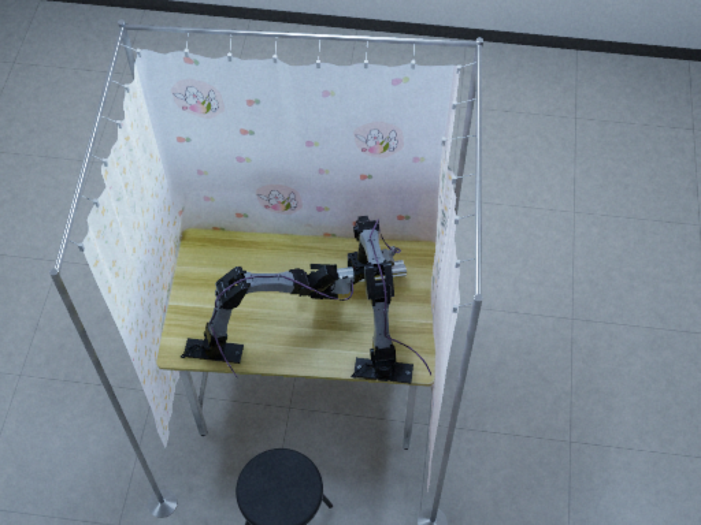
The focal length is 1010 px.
Q1. Depth comparison between the spot at x=30, y=458 and the spot at x=67, y=230: which is farther?
A1. The spot at x=30, y=458.

Q2. how far behind the spot at x=478, y=49, depth-wise, is the spot at x=91, y=468 in meters?
A2. 1.16 meters.

Q3. From this vantage point, how far off is the spot at x=316, y=350 in meters?
A3. 3.69 meters.

